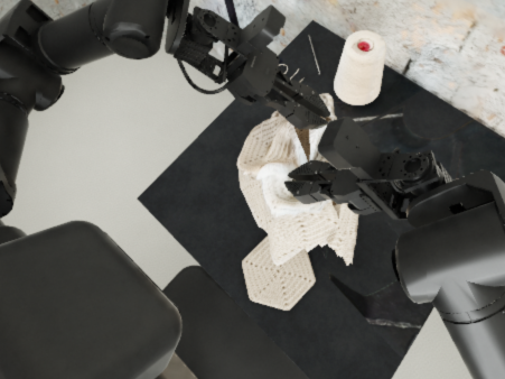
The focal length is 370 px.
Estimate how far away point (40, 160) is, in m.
1.818
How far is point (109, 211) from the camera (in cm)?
170.3
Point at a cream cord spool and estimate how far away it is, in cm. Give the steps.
Position in the image: (362, 59)
Edge pixels: (354, 105), (365, 30)
Size in pixels = √((365 - 354)² + (105 - 30)²) = 76 px
Actual size ≈ 18.6 cm
Distance from the camera = focal length × actual size / size in pixels = 370 × 18.6 / 76 = 90.6 cm
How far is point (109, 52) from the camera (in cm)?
56.3
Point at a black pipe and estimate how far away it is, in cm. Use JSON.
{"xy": [230, 7], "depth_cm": 111.4}
